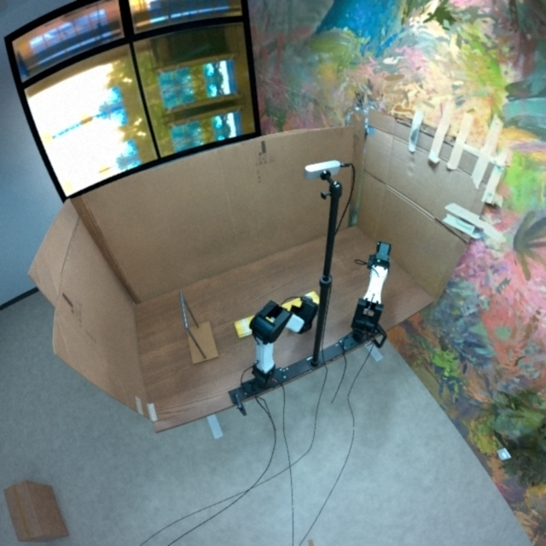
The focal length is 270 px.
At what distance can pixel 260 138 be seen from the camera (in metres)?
1.218

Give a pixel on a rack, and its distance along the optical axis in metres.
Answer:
(204, 347), 1.281 metres

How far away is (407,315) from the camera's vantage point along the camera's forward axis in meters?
1.327

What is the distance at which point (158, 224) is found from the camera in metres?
1.282

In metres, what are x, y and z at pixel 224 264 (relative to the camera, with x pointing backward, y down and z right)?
(-1.622, -0.054, -0.291)

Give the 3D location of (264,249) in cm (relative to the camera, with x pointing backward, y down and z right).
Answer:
(-168.2, -14.6, -5.0)

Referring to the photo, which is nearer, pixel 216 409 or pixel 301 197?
pixel 216 409

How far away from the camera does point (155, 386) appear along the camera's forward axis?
1.152m

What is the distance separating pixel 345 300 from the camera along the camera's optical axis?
1.433 metres

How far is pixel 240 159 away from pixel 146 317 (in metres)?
1.019

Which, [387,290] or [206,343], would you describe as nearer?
[206,343]

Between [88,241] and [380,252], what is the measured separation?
4.423 ft

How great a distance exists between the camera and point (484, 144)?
0.776m

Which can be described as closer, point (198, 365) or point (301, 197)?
point (198, 365)

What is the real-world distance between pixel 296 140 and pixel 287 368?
113.1 cm

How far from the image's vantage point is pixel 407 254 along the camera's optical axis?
4.870 feet

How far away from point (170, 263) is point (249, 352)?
0.667m

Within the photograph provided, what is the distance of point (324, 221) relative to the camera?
5.713 ft
